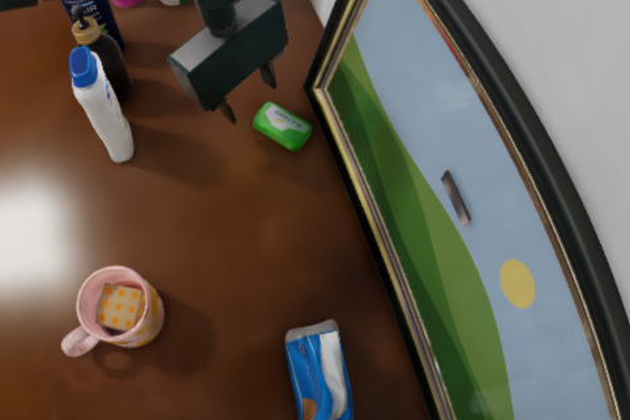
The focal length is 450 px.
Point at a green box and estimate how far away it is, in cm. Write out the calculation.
Position in the image: (275, 125)
Edges: (258, 111), (306, 140)
Apparent size = √((306 - 258)² + (140 - 111)²) = 56 px
Physical size ≈ 9.0 cm
Distance = focal length × physical size / apparent size = 450 × 9.0 / 56 = 72.3 cm
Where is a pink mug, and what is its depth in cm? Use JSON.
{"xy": [154, 312], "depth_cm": 54.9}
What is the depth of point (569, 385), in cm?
34.4
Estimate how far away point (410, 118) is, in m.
0.506
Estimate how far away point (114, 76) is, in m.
0.651
